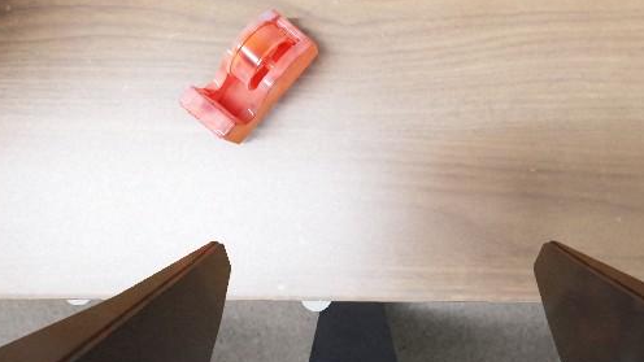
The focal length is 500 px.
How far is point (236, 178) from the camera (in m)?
0.327
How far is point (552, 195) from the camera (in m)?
0.331
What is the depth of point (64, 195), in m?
0.325
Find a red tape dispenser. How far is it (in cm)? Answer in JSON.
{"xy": [268, 36], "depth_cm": 27.8}
